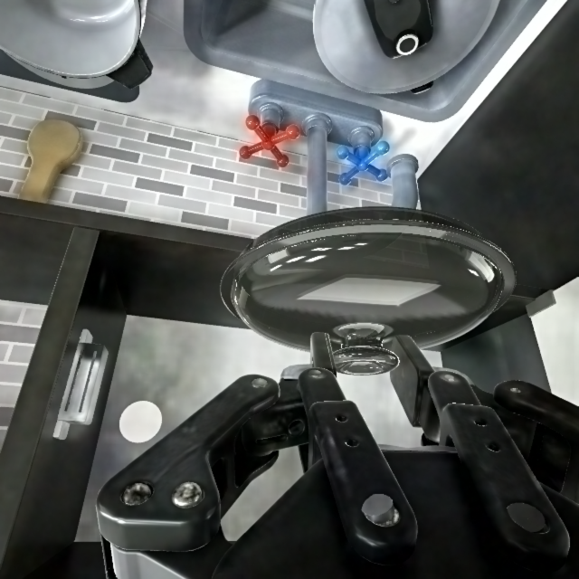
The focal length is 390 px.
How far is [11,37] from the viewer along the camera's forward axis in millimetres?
270

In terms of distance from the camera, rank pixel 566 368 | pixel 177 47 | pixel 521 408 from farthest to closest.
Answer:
pixel 177 47 → pixel 566 368 → pixel 521 408

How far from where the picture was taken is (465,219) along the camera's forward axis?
35.8 centimetres

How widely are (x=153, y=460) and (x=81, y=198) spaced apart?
31.3 cm

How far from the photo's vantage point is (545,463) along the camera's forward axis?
4.55 inches

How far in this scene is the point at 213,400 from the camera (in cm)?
10.9

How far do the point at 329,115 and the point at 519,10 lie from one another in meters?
0.157

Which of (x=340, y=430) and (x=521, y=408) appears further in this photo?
(x=521, y=408)

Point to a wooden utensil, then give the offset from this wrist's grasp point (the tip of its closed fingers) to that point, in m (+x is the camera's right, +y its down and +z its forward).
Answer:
[51, 146], offset (-0.238, -0.153, 0.166)

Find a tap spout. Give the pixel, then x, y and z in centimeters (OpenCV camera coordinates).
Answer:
[315,206], at (2.1, -6.7, 31.0)

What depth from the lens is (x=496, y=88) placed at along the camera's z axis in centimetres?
34.3

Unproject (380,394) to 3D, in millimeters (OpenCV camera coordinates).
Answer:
(78, 91, 332)

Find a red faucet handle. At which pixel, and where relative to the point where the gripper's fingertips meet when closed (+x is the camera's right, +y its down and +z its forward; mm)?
(270, 137), offset (-47, -158, 162)

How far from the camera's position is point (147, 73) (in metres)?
0.283

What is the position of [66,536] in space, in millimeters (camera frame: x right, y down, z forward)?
(-125, 138, 217)

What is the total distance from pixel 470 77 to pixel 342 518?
0.378 m

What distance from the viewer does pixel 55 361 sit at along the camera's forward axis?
16.6 cm

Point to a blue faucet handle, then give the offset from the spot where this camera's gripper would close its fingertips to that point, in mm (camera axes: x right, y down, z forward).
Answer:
[362,158], offset (36, -147, 182)

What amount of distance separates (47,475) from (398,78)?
14.07 inches

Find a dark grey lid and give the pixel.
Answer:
(433,282)

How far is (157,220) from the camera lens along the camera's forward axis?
13.56 inches
